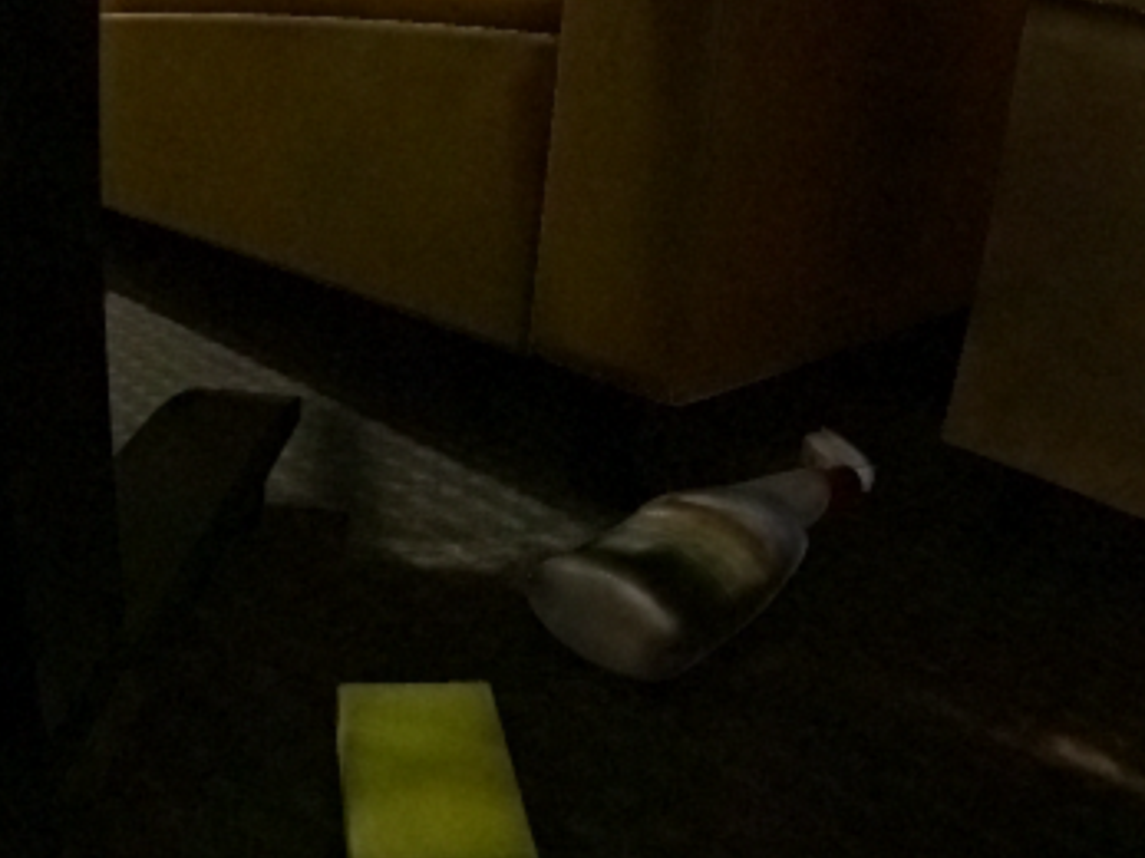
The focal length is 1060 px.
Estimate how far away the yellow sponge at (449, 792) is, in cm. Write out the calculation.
Actual size ≈ 6.8 cm
Edge pixels: (343, 801), (517, 787)
Size in the image = √((517 - 343)² + (801 - 787)²) = 175 px
Distance = focal length · actual size / size in the image = 1060 · 6.8 / 175 = 41.2 cm
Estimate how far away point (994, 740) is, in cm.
46.8
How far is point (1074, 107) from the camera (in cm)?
47.8
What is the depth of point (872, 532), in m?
0.665
